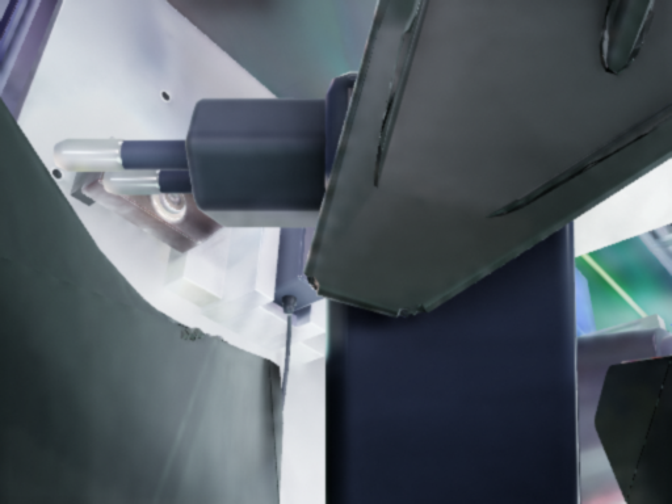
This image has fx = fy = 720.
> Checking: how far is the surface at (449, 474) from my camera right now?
74mm
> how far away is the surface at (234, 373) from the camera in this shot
63mm
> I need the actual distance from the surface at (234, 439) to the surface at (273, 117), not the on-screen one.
36mm
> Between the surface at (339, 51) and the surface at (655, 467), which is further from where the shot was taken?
The surface at (339, 51)
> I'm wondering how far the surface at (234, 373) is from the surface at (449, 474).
26mm
